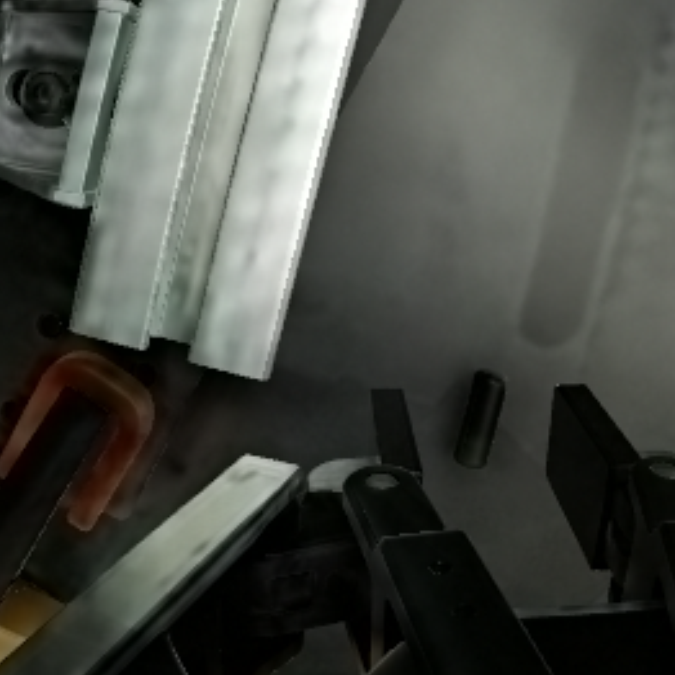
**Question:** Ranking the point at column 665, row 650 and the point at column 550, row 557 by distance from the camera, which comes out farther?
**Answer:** the point at column 550, row 557

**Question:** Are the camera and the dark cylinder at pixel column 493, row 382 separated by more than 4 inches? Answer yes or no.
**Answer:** yes

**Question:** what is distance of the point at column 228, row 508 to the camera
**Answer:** 4.3 inches

